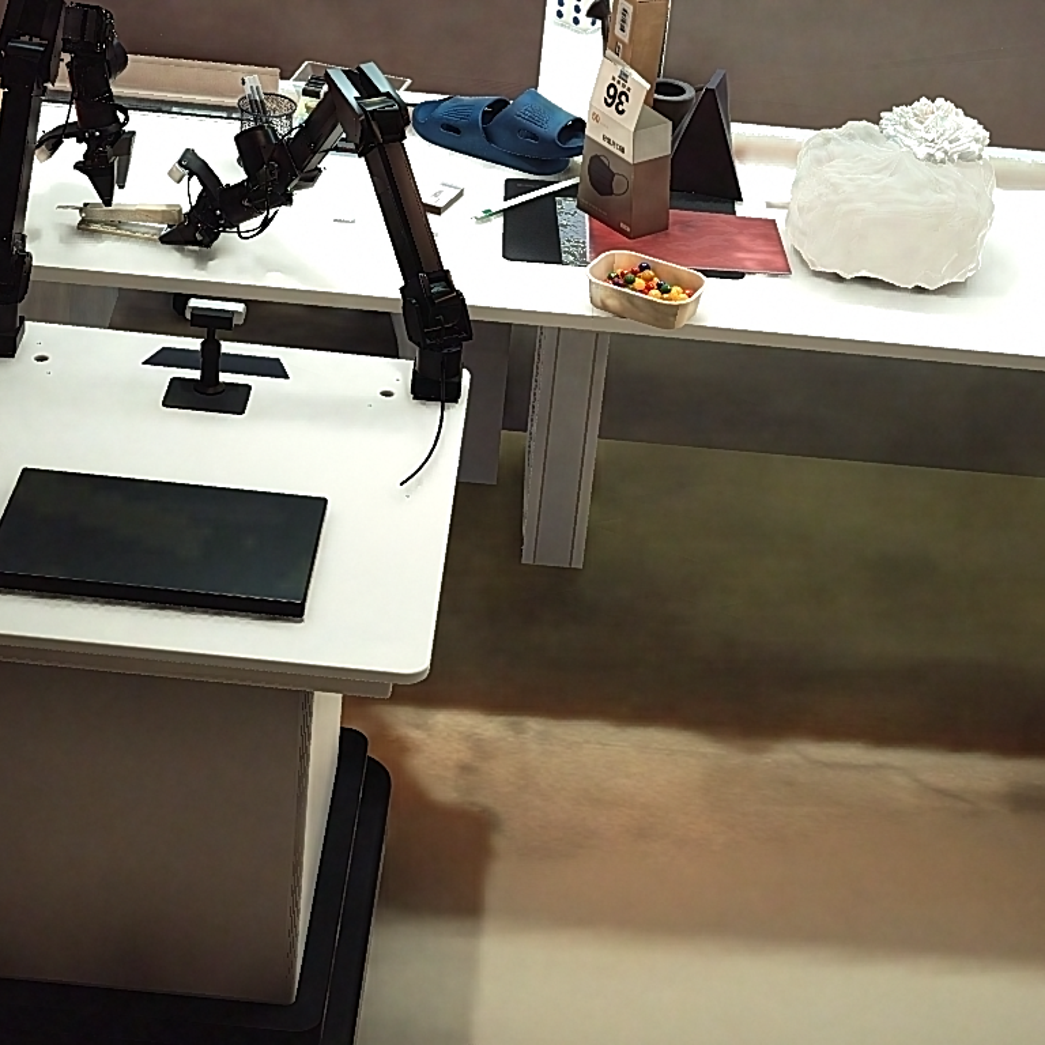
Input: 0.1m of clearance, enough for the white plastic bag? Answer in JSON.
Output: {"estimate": false}
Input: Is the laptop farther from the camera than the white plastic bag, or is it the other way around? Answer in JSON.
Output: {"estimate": "white plastic bag"}
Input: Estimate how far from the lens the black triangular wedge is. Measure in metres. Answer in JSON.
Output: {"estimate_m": 4.39}
